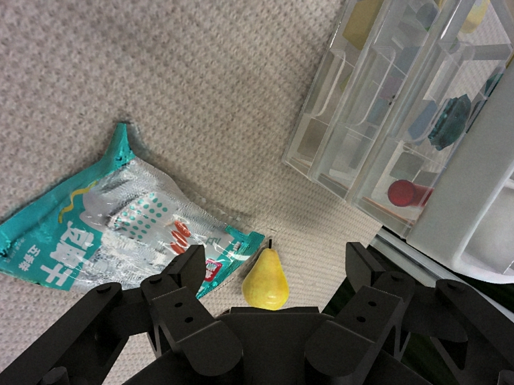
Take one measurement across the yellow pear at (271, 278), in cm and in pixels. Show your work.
Actual span ~ 6.4 cm
Edges: (253, 267), (289, 289)
Span in the image = sqrt((289 - 253)**2 + (289 - 267)**2) = 42 px
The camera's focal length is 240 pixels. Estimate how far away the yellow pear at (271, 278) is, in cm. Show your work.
Distance = focal length * actual span / span in the image = 240 * 6.4 / 42 = 36.6 cm
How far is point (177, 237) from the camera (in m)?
0.26
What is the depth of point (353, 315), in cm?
7.0
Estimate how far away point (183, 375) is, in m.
0.06
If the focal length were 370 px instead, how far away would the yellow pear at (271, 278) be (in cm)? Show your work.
Distance = focal length * actual span / span in the image = 370 * 6.4 / 42 = 56.4 cm
